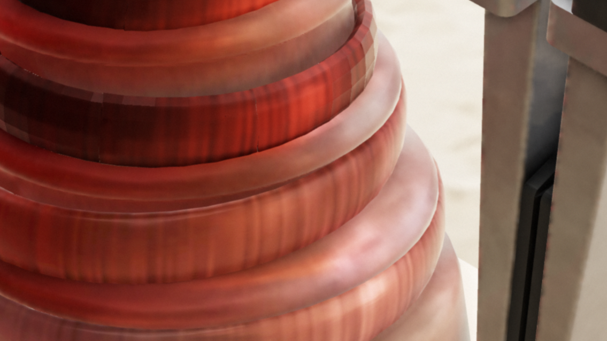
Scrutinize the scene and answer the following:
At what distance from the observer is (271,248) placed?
0.591 meters

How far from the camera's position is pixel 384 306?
0.610 metres

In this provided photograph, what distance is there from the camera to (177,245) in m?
0.584

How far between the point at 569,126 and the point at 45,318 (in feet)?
1.080

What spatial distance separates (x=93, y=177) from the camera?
0.582 m

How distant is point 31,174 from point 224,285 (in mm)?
56

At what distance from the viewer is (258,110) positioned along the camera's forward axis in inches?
22.75

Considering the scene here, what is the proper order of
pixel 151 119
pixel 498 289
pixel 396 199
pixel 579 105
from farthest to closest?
pixel 396 199, pixel 151 119, pixel 498 289, pixel 579 105

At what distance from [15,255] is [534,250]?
310 mm

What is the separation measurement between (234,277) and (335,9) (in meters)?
0.072

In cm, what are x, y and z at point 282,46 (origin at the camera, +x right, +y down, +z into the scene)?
(-0.5, -3.1, 58.4)

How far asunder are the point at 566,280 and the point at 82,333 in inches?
12.02

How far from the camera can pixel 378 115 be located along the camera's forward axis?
0.604 meters

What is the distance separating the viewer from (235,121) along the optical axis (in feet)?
1.891

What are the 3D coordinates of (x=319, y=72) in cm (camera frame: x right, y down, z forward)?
(0.4, -2.5, 58.7)

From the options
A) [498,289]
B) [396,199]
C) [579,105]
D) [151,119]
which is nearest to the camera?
[579,105]

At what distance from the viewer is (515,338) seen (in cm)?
32.0

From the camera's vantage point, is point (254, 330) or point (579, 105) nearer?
point (579, 105)

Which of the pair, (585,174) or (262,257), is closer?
(585,174)

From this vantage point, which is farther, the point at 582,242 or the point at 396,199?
the point at 396,199

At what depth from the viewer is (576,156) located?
0.954ft

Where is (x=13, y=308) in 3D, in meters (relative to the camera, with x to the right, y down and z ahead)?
(-0.075, 0.036, 0.605)
